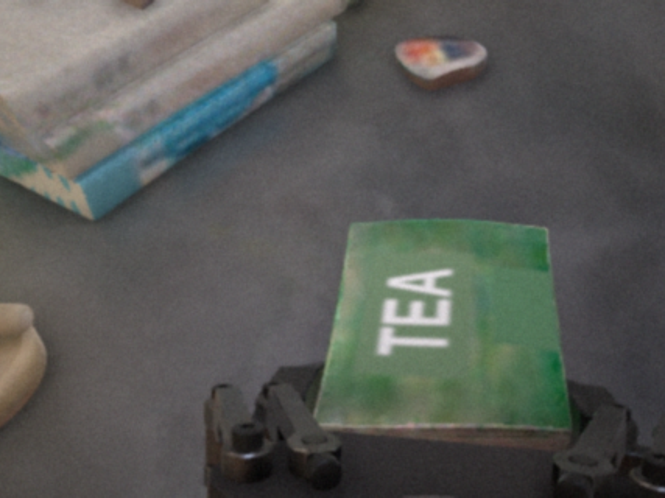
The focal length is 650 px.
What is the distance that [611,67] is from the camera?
0.435 m

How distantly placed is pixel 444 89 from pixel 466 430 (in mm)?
300

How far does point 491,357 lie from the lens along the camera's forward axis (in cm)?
19.4

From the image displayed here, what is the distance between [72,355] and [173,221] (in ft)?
0.305

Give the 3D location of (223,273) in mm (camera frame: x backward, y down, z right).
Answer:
(-332, 12, -56)

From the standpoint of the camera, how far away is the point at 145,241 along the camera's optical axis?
1.157 feet

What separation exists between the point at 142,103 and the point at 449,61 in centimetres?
20.4

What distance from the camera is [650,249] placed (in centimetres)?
31.9

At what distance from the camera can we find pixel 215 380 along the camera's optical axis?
0.288 m

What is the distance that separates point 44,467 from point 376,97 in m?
0.292

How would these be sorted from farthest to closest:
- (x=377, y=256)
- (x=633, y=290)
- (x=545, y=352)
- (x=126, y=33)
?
(x=126, y=33)
(x=633, y=290)
(x=377, y=256)
(x=545, y=352)

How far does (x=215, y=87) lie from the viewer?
39.7 cm

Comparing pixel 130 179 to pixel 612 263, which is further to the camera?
pixel 130 179

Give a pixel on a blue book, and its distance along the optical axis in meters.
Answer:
[94, 204], 0.360 meters

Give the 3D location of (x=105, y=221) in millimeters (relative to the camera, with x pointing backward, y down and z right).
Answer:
(-367, -15, -128)

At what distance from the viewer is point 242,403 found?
0.490 ft

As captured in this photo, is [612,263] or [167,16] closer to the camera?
[612,263]

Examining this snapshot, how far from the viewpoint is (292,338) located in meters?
0.300
